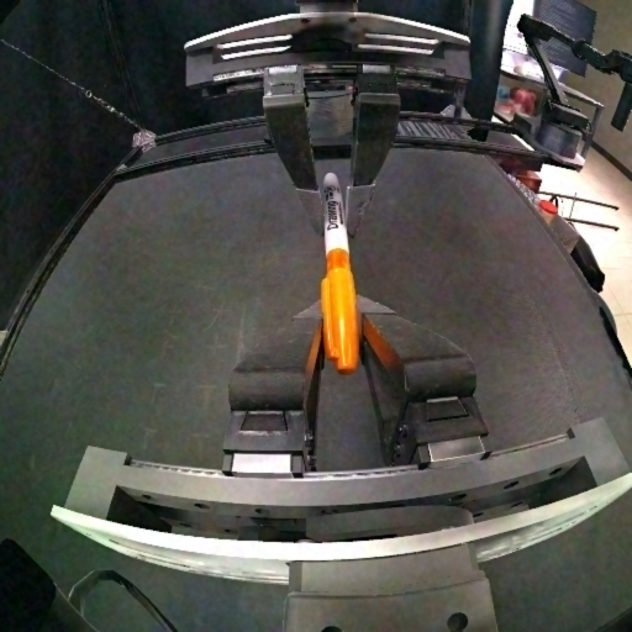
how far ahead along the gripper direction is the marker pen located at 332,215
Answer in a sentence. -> Only counting the approach direction, the marker pen located at 332,215 is forward of the fingertip plane by 5.3 cm.
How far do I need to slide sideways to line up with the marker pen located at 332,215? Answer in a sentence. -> Centering the tool tip on the marker pen located at 332,215 calls for a sideways translation of 0.2 cm to the left.
